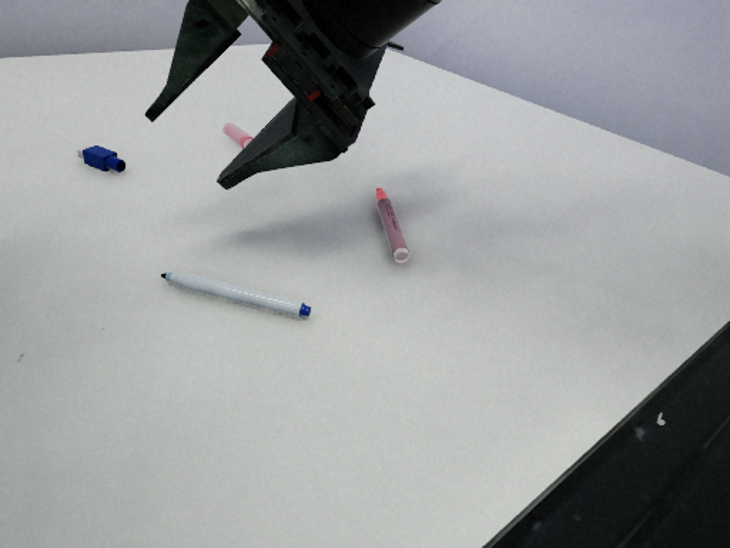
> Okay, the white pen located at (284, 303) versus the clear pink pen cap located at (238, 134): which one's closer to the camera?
The white pen.
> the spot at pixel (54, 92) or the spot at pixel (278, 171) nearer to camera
The spot at pixel (278, 171).
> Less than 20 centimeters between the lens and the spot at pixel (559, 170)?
No.
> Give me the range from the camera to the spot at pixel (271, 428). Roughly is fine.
24 centimeters.
